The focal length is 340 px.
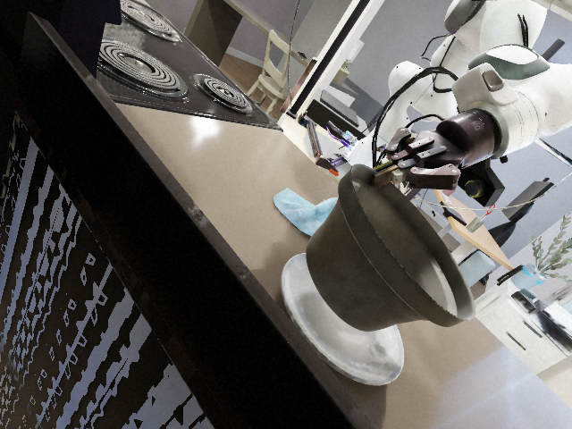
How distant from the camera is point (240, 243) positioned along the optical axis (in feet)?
1.593

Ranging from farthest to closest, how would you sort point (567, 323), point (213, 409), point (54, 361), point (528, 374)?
point (567, 323) > point (528, 374) > point (54, 361) > point (213, 409)

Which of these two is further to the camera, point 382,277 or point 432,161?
point 432,161

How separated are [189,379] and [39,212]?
1.166 feet

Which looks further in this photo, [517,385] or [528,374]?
[528,374]

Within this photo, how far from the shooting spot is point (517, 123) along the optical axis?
444 millimetres

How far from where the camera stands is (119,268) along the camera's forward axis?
0.388 meters

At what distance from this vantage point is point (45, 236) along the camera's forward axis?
1.633 feet

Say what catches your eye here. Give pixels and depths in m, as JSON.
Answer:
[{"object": "grey round container", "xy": [360, 277], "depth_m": 0.350}]

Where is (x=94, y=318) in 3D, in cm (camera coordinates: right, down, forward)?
(-24.2, 13.1, 42.4)

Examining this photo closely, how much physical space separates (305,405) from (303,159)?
73.6 cm

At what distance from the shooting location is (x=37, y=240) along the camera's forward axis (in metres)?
0.496

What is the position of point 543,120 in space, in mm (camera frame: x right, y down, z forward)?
(347, -127, 452)

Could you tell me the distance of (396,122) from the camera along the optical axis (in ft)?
3.784

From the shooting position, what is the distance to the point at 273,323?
0.255 metres

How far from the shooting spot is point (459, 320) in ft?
1.108

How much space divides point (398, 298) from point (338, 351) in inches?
5.20

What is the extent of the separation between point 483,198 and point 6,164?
741 mm
